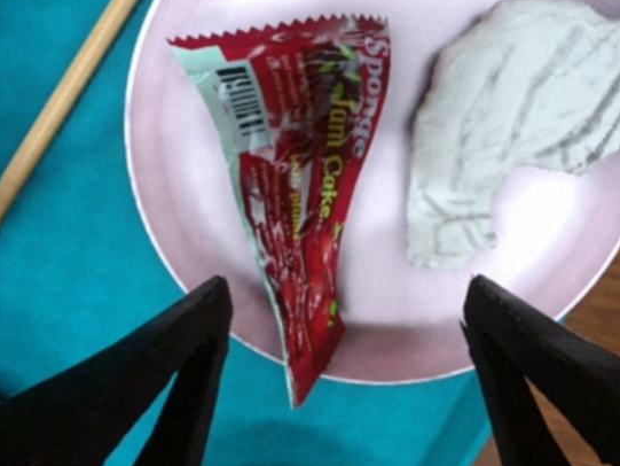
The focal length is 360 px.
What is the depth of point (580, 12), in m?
0.111
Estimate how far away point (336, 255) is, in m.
0.137
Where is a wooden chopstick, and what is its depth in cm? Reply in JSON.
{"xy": [53, 110], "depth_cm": 13.7}
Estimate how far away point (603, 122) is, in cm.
11.8
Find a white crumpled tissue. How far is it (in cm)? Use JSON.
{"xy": [485, 123], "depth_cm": 11.8}
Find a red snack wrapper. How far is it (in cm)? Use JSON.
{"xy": [295, 163], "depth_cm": 12.5}
